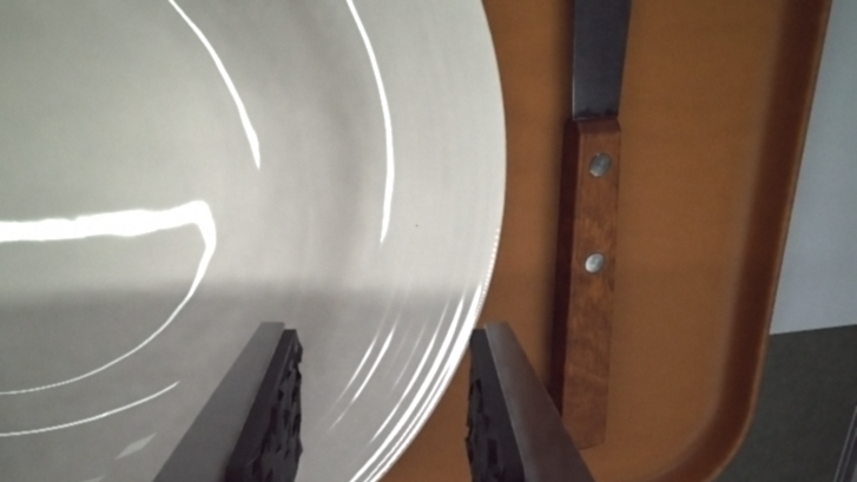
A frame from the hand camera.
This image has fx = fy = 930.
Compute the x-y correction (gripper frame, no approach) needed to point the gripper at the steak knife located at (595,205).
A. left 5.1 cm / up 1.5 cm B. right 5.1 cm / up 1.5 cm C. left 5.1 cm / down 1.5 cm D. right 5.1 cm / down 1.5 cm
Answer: B.
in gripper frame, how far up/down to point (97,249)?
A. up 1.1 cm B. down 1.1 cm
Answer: A.
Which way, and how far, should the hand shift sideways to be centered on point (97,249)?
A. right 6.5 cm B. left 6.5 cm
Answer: B.
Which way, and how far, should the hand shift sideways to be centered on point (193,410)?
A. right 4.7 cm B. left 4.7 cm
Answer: B.
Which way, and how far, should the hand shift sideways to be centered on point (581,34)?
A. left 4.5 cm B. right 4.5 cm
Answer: B.
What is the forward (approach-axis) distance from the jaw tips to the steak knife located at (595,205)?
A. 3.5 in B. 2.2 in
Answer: A.
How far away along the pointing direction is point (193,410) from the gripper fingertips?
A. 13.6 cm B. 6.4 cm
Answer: B.
